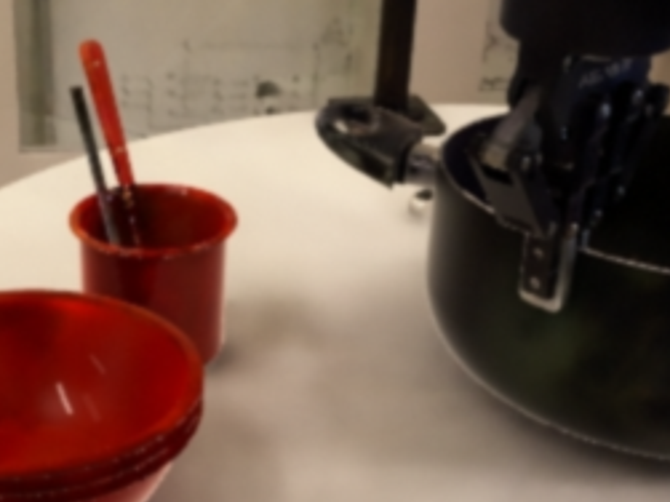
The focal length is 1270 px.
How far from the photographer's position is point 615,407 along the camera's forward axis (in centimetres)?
61.0

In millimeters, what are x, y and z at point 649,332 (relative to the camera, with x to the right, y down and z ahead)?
(138, 36, 590)

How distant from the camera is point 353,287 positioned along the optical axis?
2.611 ft

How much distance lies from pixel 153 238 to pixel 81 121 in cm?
8.0

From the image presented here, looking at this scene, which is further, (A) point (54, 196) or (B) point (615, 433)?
(A) point (54, 196)

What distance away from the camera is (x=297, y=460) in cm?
62.5

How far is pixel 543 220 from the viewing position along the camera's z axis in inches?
21.81

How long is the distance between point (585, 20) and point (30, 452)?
307mm

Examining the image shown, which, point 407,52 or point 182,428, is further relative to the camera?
point 407,52

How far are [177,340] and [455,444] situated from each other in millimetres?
158

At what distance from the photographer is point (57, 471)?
480 millimetres

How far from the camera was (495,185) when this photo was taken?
54.6 cm

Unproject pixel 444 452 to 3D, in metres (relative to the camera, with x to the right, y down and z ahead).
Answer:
(0.053, 0.100, 0.642)

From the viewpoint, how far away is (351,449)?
637 mm

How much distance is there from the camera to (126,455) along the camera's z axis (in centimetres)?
49.6

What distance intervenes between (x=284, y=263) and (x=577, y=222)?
0.278 m

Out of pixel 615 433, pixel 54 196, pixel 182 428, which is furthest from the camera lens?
pixel 54 196
